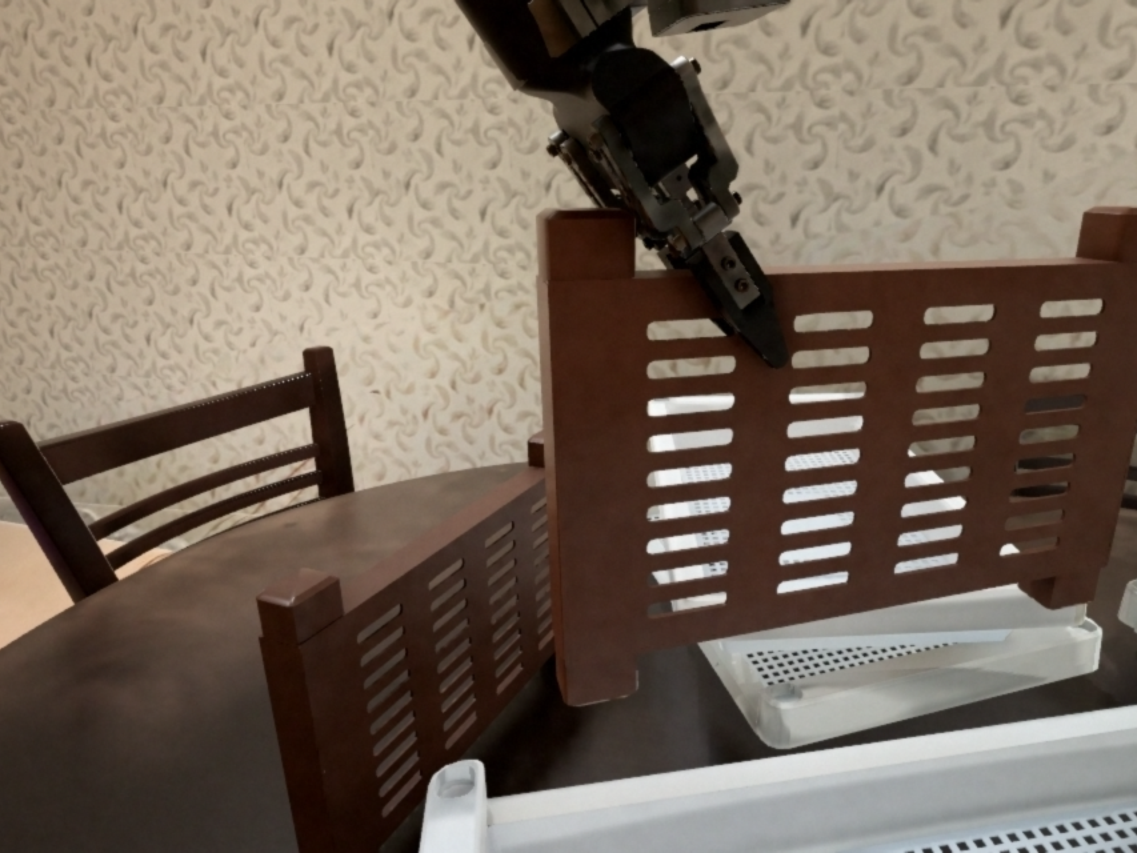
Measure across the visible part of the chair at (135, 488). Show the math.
True size ≈ 39.1 cm
Edge pixels: (21, 515), (347, 439)
Apparent size = sqrt((347 - 21)^2 + (515 - 439)^2) = 335 px
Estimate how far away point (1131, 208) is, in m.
0.35
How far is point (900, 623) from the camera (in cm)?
54.1
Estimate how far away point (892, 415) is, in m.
0.34
